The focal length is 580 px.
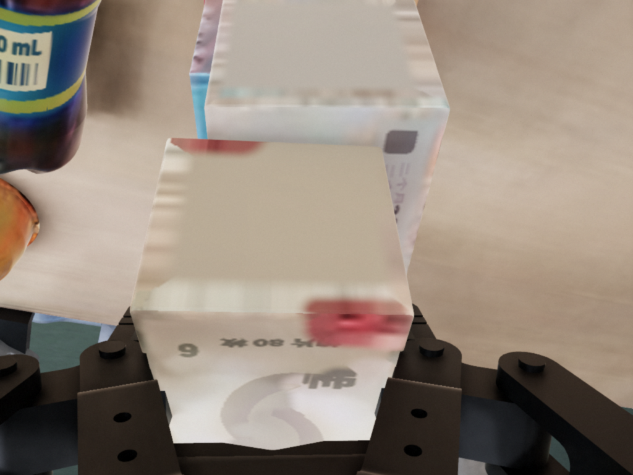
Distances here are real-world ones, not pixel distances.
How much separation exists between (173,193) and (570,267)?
1.230ft

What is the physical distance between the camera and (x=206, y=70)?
19.4 centimetres

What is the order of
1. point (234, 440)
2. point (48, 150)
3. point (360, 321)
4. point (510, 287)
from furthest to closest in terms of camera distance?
point (510, 287) > point (48, 150) > point (234, 440) > point (360, 321)

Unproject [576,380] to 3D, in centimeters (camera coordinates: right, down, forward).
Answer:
(4.8, 2.6, 10.6)

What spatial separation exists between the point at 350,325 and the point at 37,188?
30.9 centimetres

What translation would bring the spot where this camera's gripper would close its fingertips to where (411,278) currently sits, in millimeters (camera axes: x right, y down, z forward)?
(82, 8, 275)

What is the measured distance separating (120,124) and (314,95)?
0.710 ft

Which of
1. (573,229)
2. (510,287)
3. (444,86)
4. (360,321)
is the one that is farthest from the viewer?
(510,287)

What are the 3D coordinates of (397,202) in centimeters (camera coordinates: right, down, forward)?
(2.2, -1.0, 15.8)

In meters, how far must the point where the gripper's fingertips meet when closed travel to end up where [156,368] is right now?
0.045

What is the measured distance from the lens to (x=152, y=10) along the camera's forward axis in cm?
27.6

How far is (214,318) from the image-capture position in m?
0.104

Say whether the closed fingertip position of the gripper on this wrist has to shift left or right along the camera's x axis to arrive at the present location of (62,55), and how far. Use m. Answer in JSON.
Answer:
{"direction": "left", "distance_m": 0.093}

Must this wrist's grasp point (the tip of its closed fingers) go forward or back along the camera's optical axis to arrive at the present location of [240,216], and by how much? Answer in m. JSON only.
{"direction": "back", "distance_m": 0.035}

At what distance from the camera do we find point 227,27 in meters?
0.160

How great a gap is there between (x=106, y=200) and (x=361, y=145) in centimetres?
26.3

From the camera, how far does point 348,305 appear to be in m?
0.107

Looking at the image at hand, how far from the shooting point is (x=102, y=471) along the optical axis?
72 mm

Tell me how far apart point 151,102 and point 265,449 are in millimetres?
262

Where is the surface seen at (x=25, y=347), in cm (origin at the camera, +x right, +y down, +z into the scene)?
(-23.3, 8.8, 46.3)

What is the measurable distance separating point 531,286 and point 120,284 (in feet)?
1.016

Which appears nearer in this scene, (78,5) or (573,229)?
(78,5)

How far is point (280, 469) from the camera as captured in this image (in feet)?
0.271

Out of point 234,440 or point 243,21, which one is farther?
point 243,21

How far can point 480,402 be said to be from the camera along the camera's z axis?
0.109 metres

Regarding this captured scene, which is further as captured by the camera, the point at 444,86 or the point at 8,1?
the point at 444,86

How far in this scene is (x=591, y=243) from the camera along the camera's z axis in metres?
0.408
